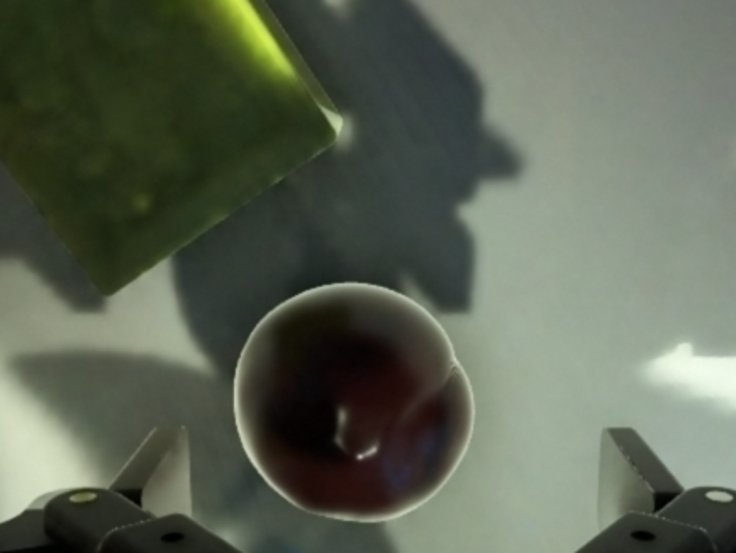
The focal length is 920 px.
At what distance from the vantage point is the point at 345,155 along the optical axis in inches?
8.71

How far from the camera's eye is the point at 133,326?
0.230 metres

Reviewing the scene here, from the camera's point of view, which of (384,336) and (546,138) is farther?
(546,138)

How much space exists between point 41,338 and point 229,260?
0.052m

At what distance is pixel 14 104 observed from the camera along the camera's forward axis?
167 millimetres

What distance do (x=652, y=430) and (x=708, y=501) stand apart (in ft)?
0.337

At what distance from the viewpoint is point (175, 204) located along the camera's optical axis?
0.563ft

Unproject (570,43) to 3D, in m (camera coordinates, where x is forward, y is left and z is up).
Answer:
(0.216, -0.047, 0.054)

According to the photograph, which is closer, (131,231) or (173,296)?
(131,231)

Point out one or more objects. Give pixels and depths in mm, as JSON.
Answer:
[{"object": "yellow-green toy block", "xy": [114, 116], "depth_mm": 167}, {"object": "dark red toy plum", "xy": [345, 414], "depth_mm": 179}]

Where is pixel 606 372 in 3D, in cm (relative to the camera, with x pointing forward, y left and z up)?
(23.4, -6.1, -2.4)

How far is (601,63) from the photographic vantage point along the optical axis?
217 millimetres

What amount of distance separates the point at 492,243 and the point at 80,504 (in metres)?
0.123

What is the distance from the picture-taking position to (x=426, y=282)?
228mm

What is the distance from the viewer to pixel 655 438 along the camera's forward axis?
23.8 cm

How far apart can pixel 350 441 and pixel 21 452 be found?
0.343 ft

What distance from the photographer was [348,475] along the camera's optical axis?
7.18 inches
